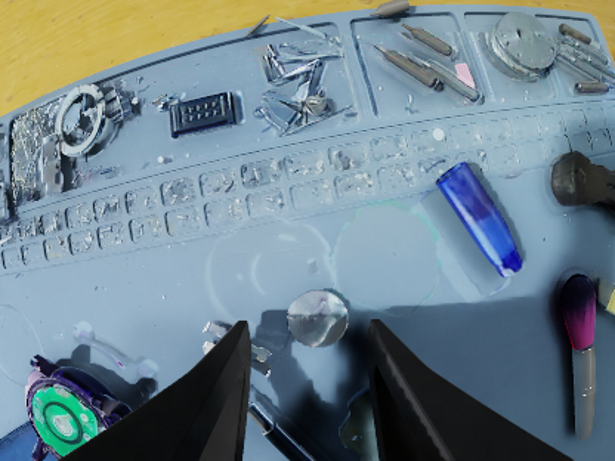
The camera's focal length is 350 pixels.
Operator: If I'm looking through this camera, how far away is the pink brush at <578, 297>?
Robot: It's 0.10 meters away.
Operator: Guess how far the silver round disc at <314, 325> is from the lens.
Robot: Somewhere near 0.11 meters.
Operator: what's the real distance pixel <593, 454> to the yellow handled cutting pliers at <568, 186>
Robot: Best guess: 0.15 meters.
